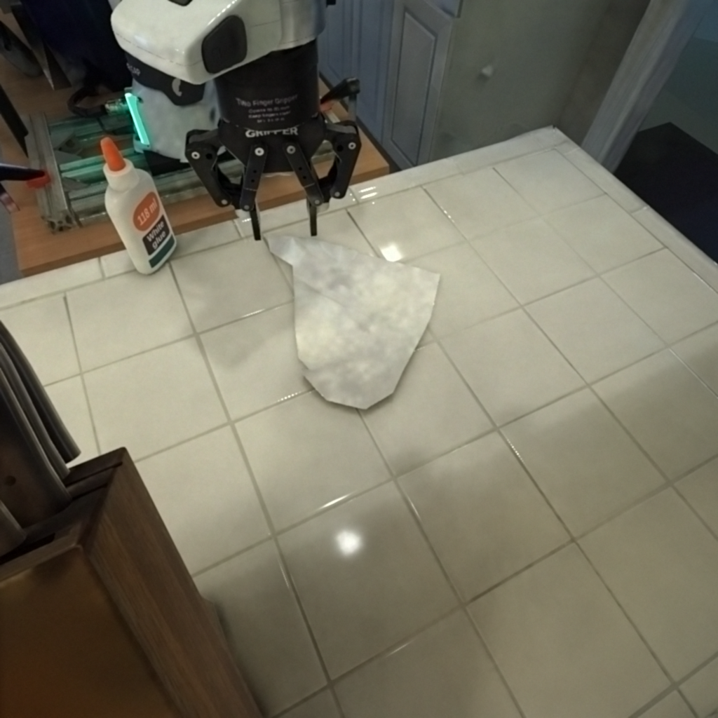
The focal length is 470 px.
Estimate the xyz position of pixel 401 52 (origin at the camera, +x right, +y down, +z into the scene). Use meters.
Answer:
(0.147, -1.064, 1.647)

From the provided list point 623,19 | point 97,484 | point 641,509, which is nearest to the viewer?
point 97,484

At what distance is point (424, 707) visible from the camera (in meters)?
0.33

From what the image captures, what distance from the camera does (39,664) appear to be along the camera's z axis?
6.38 inches

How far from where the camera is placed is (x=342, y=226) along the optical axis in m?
0.58

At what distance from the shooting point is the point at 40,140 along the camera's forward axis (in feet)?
2.63

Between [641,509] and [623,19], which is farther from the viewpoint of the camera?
[623,19]

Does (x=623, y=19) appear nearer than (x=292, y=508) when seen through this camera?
No

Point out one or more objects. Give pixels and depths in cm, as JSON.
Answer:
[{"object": "white glue bottle", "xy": [139, 200], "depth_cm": 46.4}, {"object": "white paper towel", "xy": [376, 317], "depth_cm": 50.1}]

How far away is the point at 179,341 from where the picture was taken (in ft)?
1.59

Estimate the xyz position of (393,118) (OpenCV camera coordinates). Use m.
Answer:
(0.133, -0.940, 1.859)

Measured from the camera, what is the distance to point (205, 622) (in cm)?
27.7

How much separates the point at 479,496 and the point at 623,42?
5.867ft

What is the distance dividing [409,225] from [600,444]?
32.8 cm

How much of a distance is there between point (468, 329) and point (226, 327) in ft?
0.84

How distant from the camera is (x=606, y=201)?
0.63 meters

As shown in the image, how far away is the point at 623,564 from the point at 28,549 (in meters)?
0.41

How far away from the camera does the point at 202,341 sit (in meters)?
0.49
